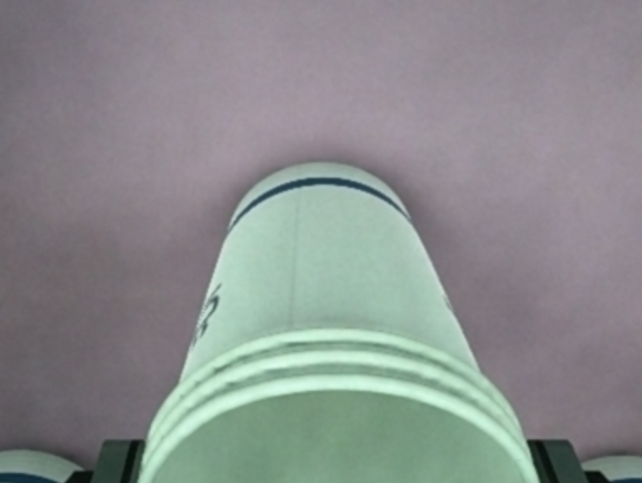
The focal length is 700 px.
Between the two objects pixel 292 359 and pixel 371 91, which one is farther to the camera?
pixel 371 91

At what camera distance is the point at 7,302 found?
8.43 inches

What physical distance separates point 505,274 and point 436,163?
0.145 ft

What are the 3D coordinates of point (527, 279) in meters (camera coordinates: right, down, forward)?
(0.062, 0.012, 0.215)

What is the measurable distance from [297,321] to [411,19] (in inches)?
3.52

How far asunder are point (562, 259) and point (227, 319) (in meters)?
0.120

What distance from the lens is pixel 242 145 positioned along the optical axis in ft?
0.621

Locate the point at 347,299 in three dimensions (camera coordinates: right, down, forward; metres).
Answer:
(0.005, 0.011, 0.128)

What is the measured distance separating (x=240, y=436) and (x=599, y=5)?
0.136 meters

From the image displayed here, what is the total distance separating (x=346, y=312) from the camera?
124mm

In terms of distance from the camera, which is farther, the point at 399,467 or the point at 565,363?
the point at 565,363

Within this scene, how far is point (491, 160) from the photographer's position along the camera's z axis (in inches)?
7.64

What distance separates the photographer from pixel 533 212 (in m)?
0.203

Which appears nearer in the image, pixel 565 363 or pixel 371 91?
pixel 371 91

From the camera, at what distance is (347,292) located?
5.11 inches

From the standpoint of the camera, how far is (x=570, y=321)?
22.4 cm

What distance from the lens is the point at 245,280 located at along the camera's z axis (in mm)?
143
